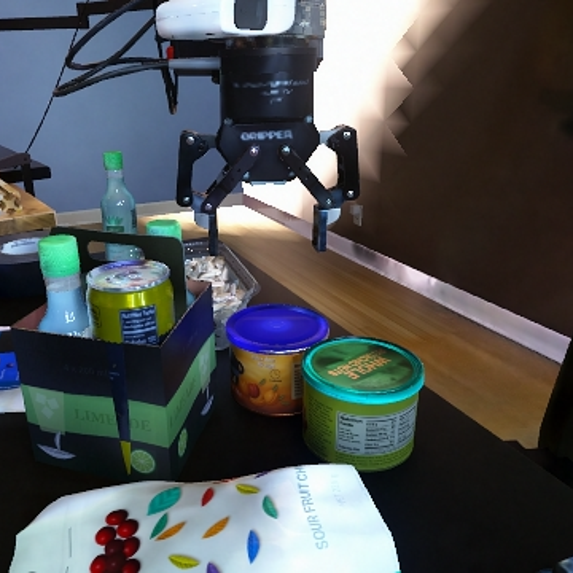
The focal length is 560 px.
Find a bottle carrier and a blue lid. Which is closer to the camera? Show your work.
Bottle carrier: pixel (83, 405), depth ≈ 38.2 cm
Blue lid: pixel (307, 328), depth ≈ 47.1 cm
Compare the depths: 38.2 < 47.1
Closer: bottle carrier
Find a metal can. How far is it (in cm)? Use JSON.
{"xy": [113, 319], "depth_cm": 34.7}
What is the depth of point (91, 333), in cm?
36.9
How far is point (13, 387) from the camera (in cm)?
50.5
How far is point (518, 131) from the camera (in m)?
2.069
